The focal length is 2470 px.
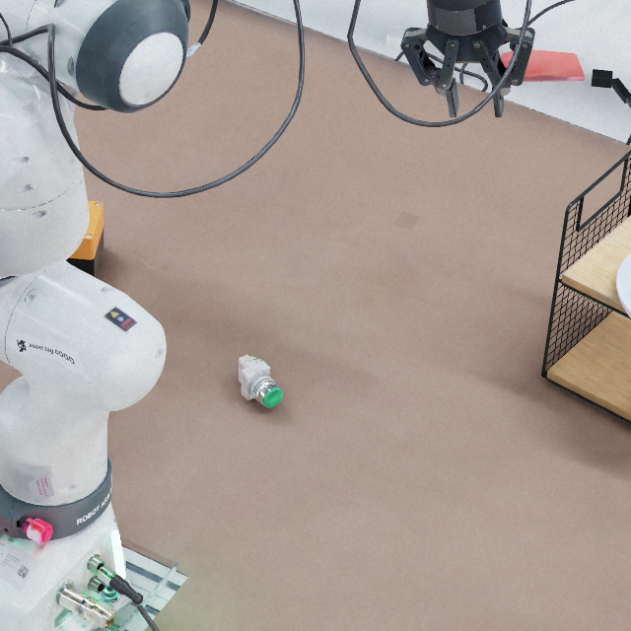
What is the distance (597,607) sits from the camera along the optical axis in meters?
2.544

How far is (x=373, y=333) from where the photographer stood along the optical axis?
2.860 metres

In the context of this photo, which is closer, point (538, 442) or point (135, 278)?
point (538, 442)

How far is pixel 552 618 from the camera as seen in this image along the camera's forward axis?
8.301 ft

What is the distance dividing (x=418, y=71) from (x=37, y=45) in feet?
1.933

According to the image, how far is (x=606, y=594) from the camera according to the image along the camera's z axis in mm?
2559

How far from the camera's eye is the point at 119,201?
3.032 metres

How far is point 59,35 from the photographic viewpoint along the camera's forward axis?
81.18 inches

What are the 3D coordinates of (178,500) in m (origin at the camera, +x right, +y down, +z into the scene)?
(-0.146, 0.198, 2.643)

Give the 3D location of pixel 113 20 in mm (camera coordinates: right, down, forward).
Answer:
(-167, -244, 2040)

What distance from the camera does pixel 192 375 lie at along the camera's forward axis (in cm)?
279.5

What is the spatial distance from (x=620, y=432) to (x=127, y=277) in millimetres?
614

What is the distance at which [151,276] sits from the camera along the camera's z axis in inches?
115.16

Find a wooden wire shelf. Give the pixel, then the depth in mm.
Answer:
[581,374], 2789 mm

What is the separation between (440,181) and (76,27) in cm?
109.2

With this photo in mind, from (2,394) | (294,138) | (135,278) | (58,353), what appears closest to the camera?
(58,353)

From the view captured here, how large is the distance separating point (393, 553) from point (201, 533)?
0.204m

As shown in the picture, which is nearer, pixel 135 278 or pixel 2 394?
pixel 2 394

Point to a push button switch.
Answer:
(257,374)
